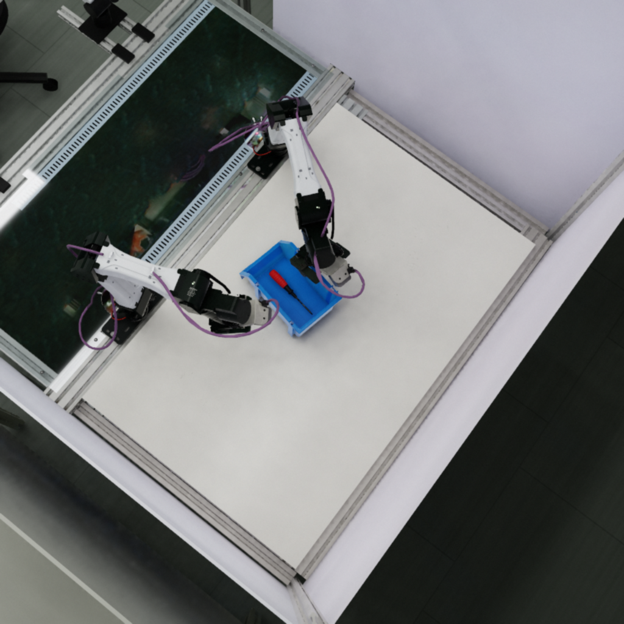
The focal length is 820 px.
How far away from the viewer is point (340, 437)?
7.034 feet

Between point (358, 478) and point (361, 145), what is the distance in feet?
3.104

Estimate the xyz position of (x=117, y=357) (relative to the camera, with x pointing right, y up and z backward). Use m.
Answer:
(-0.515, -0.120, -2.171)

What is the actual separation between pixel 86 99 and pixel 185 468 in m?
1.104

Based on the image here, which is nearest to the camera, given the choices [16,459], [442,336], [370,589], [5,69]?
[16,459]

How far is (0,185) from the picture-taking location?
2.276 m

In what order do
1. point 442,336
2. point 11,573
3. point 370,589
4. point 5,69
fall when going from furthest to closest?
point 5,69 > point 370,589 > point 442,336 > point 11,573

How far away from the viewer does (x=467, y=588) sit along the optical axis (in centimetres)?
278.9

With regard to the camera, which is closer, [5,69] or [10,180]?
[10,180]

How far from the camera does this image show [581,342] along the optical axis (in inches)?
119.66

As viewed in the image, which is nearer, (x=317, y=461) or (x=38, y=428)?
(x=317, y=461)

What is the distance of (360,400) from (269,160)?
0.731 metres

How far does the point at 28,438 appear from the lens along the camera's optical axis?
2.849 meters

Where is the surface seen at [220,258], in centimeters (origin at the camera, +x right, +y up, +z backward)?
(-25.1, 14.7, -225.8)

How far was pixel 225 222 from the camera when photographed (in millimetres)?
2299

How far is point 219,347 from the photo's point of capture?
7.190ft

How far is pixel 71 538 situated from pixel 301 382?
0.889m

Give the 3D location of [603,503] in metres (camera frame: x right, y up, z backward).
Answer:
(1.026, -0.675, -2.887)

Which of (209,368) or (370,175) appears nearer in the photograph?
(209,368)

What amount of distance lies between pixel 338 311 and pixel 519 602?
4.252ft

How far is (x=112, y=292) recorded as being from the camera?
1991 mm

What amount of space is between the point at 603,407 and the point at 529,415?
278mm

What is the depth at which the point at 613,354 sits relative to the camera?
3033 mm
